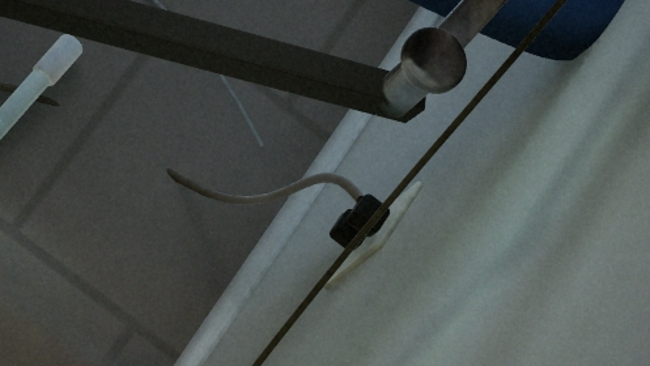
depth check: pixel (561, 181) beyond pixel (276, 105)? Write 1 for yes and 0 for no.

0

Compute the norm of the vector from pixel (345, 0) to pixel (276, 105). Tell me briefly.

0.16 m or so.

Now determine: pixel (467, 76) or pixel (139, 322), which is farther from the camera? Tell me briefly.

Probably pixel (139, 322).

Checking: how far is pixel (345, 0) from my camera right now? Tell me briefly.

Its depth is about 2.76 m.

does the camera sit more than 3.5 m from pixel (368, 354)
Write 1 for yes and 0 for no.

0

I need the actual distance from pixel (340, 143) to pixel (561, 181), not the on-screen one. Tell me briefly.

I get 1.08 m.

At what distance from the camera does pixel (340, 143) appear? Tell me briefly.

Roughly 2.61 m.

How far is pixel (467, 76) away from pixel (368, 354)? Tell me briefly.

Somewhere around 0.53 m.

